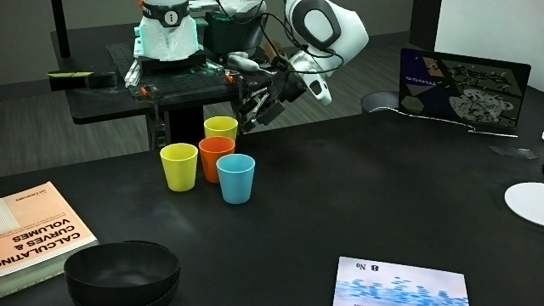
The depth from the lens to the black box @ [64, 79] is 1.4 metres.
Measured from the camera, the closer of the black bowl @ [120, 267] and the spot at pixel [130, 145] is the black bowl @ [120, 267].
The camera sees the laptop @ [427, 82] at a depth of 1.5 metres.
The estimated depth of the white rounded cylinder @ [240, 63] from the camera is 1.5 metres.
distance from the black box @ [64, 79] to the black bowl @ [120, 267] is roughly 0.7 metres
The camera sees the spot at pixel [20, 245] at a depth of 1.0 metres.
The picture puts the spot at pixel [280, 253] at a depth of 1.0 metres.
